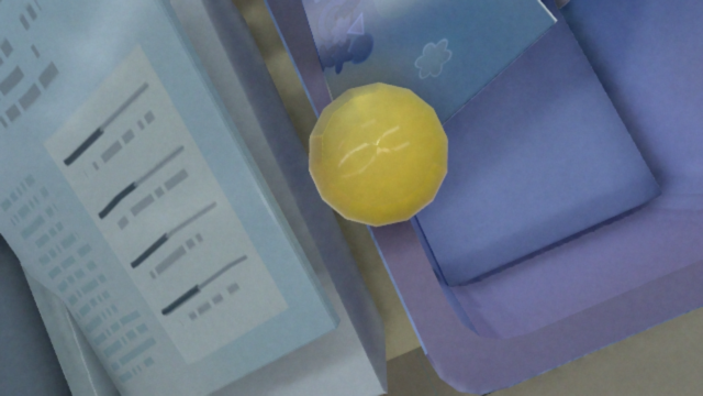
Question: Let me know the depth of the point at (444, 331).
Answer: around 0.128m

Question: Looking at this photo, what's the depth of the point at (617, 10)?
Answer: around 0.161m

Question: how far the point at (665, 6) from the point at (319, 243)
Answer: around 0.156m

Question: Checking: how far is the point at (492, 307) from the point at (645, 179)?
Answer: around 0.100m

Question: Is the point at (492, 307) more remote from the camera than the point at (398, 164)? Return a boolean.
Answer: true

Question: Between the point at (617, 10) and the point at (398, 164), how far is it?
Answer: around 0.138m

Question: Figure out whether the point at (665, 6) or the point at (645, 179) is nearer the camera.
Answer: the point at (665, 6)

